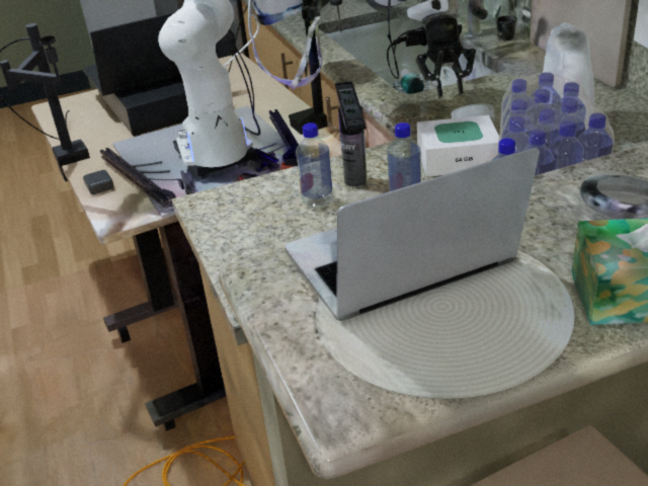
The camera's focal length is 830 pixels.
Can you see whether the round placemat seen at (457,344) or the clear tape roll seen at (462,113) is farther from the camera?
the clear tape roll
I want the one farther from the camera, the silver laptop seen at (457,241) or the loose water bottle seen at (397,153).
the loose water bottle
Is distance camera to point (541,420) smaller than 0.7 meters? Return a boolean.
false
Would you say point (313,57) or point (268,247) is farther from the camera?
point (313,57)
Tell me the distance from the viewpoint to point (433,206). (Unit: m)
roughly 1.14 meters
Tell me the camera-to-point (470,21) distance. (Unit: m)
roughly 2.44 meters
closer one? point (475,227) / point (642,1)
point (475,227)
